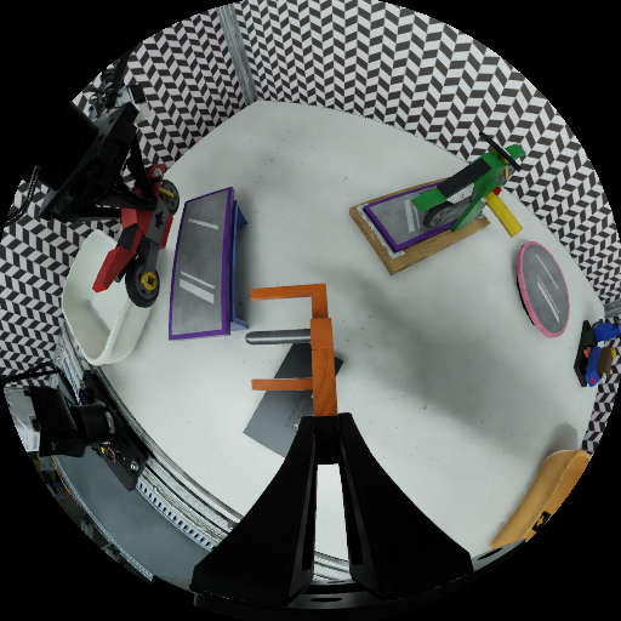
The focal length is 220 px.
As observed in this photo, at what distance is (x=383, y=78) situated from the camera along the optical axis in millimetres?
235

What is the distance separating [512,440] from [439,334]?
216 mm

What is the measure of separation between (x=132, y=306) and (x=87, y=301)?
0.233m

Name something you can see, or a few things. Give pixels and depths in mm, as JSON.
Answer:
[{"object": "round platform", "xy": [534, 286], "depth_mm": 198}, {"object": "dirt bike", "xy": [437, 200], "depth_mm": 164}, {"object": "toy motorcycle", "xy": [151, 232], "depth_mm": 160}, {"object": "mirror", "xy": [192, 261], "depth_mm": 206}, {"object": "yellow octagonal cylinder", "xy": [503, 215], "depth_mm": 152}]

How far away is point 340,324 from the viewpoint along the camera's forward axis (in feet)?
0.771

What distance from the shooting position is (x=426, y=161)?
28.6 centimetres

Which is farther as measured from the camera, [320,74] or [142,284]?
[320,74]

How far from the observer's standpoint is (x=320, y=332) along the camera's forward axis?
3.91 inches

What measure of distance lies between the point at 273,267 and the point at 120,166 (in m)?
0.197

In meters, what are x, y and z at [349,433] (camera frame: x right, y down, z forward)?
(0.014, 0.045, 0.070)

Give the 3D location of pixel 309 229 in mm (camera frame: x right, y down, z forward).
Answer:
(-1, -102, 265)

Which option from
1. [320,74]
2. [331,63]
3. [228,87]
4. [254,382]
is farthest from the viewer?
[228,87]

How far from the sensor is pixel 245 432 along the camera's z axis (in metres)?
0.201

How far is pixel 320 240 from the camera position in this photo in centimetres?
26.0

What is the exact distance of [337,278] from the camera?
247mm

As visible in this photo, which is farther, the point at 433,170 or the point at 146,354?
the point at 433,170

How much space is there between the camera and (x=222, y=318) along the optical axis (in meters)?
0.189

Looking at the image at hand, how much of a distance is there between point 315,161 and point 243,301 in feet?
0.817
